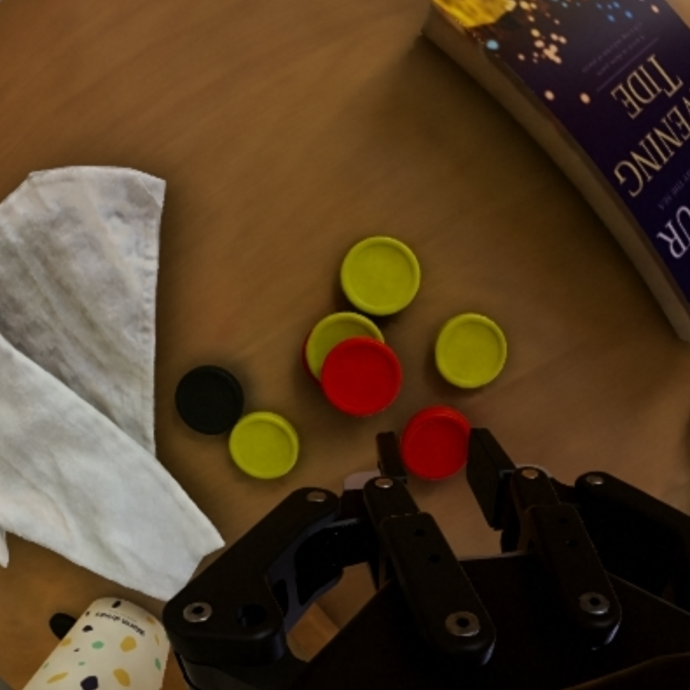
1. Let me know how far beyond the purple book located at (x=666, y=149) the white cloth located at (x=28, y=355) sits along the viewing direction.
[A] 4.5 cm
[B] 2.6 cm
[A] 4.5 cm
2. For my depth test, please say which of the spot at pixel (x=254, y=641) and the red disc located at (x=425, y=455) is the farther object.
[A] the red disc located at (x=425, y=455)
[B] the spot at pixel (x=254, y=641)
[A] the red disc located at (x=425, y=455)
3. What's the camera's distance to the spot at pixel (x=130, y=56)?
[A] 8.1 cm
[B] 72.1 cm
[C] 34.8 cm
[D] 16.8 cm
[D] 16.8 cm
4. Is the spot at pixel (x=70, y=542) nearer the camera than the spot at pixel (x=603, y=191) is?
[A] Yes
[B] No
[B] No
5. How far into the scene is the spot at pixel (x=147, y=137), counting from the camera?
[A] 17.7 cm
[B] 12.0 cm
[A] 17.7 cm
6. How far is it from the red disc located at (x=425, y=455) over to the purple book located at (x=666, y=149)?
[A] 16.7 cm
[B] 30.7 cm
[A] 16.7 cm
